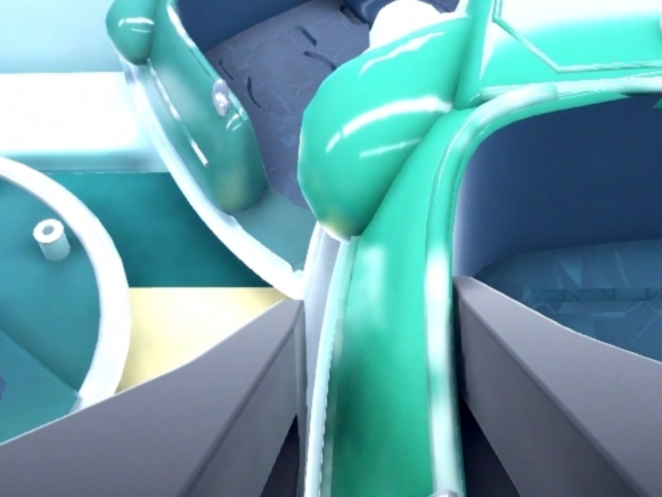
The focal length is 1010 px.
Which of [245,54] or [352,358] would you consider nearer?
[352,358]

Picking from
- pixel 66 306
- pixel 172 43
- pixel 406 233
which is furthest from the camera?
pixel 172 43

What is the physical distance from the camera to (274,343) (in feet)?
0.30

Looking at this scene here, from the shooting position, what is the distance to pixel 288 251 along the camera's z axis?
0.29m

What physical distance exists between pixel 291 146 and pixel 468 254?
0.19 meters

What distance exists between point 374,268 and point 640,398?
53mm

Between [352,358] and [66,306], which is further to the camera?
[66,306]

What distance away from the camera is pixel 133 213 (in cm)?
35.0

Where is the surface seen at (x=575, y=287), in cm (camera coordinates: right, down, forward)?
(3.3, 0.5, 13.4)

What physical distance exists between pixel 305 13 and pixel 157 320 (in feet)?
0.39

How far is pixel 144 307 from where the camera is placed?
12.73 inches

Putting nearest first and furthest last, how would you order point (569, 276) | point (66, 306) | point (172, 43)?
1. point (569, 276)
2. point (66, 306)
3. point (172, 43)

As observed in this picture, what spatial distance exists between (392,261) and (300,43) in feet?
0.83

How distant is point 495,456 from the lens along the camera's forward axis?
0.335ft

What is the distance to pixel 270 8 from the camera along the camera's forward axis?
351 mm

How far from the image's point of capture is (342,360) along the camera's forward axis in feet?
0.38

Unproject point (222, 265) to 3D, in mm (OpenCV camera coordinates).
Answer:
(-36, 5, 336)

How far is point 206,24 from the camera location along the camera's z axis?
338 mm

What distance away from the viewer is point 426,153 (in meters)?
0.11

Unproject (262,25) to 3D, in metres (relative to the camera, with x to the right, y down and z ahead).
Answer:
(-0.024, -0.077, 0.352)

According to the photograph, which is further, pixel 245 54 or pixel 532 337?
pixel 245 54

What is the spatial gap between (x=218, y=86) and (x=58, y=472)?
0.24 metres

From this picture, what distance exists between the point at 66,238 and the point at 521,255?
0.19 metres
